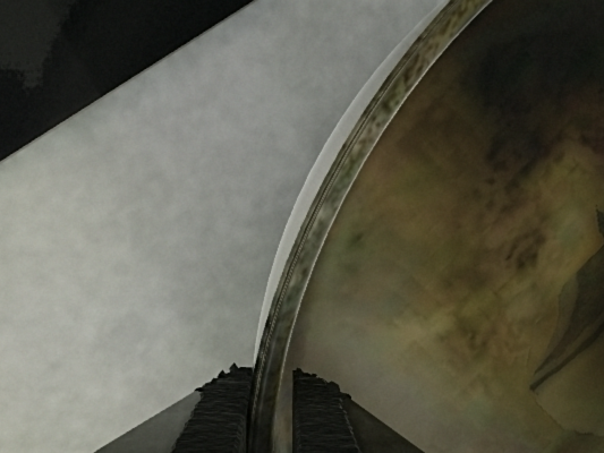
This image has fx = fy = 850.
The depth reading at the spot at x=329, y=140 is 0.157 metres.
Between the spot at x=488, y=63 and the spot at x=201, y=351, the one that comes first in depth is the spot at x=488, y=63.
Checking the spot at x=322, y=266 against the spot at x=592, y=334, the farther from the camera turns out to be the spot at x=592, y=334.
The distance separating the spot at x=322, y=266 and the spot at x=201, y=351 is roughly 0.058 metres.
